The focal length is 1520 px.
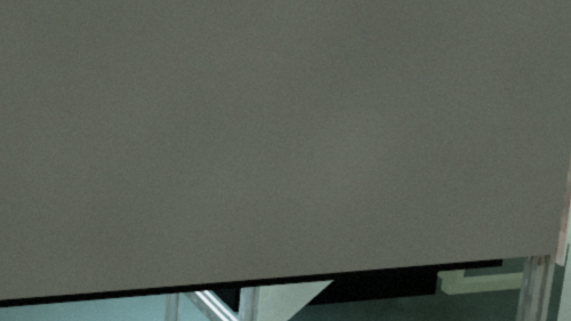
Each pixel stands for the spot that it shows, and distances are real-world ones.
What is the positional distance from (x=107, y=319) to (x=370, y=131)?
1.779 meters

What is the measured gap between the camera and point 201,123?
69.88 inches

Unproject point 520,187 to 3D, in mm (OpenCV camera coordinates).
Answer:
(307, 36, 2002)

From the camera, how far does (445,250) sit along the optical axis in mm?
1980

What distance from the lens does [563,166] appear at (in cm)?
202.3

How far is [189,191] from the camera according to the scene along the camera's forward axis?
179.4cm

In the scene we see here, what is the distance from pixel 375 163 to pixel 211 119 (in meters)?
0.234

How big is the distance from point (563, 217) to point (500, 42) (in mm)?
291

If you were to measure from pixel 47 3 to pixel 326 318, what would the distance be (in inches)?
83.06

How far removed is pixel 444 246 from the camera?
77.85 inches

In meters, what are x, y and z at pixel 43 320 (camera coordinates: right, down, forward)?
(-0.558, 0.369, 3.489)

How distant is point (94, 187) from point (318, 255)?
31.6 centimetres

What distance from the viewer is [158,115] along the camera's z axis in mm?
1749

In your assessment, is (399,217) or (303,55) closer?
(303,55)

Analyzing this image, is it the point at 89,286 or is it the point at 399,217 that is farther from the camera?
the point at 399,217

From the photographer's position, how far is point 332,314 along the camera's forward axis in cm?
368.5

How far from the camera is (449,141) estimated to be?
1.932 meters

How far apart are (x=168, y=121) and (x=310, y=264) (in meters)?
0.279

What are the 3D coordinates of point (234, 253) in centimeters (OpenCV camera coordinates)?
(-6.2, 11.2, 184.5)

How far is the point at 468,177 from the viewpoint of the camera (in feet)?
6.436

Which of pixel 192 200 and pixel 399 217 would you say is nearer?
pixel 192 200
